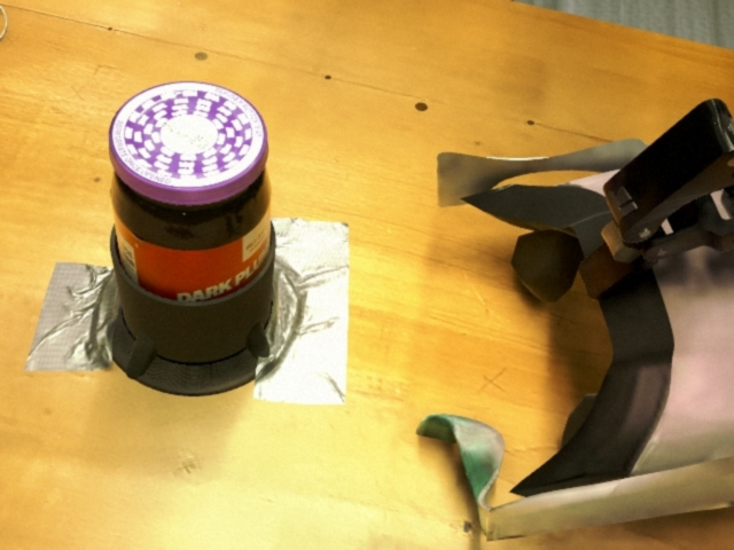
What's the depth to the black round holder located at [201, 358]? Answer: It's roughly 0.429 m from the lens.
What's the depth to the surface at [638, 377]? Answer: It's roughly 0.371 m from the lens.
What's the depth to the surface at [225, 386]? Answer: It's roughly 0.434 m from the lens.
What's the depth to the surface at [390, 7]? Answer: It's roughly 0.653 m from the lens.
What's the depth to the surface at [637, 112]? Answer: It's roughly 0.614 m from the lens.
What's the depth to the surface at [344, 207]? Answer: It's roughly 0.523 m from the lens.
